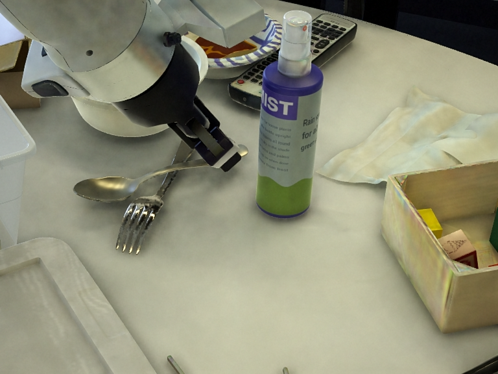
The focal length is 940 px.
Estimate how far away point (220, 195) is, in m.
0.88
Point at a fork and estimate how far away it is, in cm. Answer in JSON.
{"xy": [152, 203], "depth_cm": 83.5}
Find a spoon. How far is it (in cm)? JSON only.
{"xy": [116, 191], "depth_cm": 85.7}
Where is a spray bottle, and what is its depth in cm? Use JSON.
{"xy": [284, 149], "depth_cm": 80.5}
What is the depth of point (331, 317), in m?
0.76
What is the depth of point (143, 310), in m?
0.76
